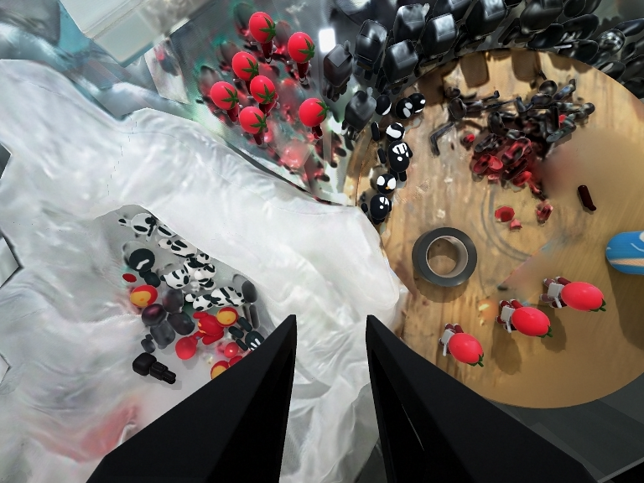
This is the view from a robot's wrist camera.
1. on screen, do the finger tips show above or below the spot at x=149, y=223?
In the image, the finger tips are below the spot at x=149, y=223.
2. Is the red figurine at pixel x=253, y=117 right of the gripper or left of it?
I'm going with left.
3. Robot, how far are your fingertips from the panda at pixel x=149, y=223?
roughly 26.0cm
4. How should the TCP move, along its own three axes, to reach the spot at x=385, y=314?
In the end effector's own frame, reaching the spot at x=385, y=314 takes a move of 5.5cm right, 7.6cm down and 10.1cm forward.
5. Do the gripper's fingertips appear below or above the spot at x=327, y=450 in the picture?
In the picture, the gripper's fingertips are above the spot at x=327, y=450.
